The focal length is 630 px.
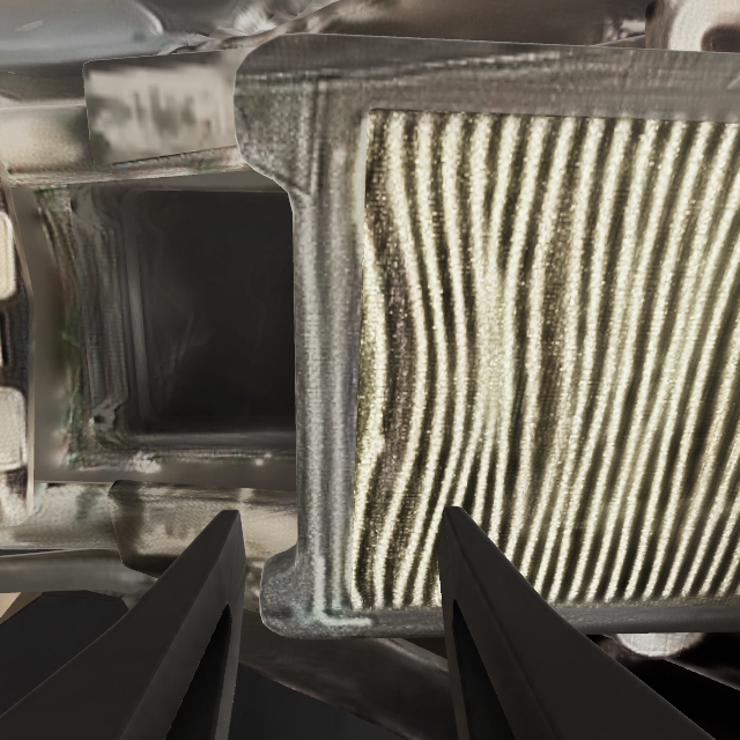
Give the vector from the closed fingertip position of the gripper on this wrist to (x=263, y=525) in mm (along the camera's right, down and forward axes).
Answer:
(-40, 37, 159)

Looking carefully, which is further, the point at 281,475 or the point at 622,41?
the point at 281,475

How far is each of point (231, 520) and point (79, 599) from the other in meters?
0.847

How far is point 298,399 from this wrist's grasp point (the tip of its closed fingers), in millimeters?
28

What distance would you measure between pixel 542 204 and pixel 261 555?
209 mm

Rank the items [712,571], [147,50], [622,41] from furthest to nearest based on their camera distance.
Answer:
1. [147,50]
2. [622,41]
3. [712,571]

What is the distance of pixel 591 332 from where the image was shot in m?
0.119

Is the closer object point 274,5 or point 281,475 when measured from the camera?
point 274,5

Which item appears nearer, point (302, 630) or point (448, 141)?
point (448, 141)

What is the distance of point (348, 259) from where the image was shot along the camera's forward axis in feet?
0.363

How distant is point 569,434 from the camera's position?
129mm

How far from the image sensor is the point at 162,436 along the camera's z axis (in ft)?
1.028

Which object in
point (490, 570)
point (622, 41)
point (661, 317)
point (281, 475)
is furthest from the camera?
point (281, 475)

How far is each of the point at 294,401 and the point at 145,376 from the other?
0.246 feet

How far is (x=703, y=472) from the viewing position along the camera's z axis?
136mm

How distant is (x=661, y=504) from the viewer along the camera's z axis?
0.457 ft

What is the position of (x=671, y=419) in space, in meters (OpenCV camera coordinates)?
(0.061, 0.010, 0.129)

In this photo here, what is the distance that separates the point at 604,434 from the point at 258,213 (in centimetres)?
21.8

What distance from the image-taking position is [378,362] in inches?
4.71

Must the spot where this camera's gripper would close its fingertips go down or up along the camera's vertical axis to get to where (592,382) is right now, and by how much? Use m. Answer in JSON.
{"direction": "up", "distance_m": 0.026}

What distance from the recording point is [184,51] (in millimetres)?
273

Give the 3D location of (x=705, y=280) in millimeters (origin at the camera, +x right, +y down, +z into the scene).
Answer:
(61, -16, 116)

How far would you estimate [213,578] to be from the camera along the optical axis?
8.5 centimetres

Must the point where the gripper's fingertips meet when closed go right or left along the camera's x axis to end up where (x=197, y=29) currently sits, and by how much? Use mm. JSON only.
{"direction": "left", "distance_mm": 63}

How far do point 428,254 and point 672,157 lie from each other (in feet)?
0.141

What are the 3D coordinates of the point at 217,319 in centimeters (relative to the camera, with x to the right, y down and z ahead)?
(-7.5, -2.5, 31.4)

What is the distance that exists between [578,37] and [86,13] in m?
0.204
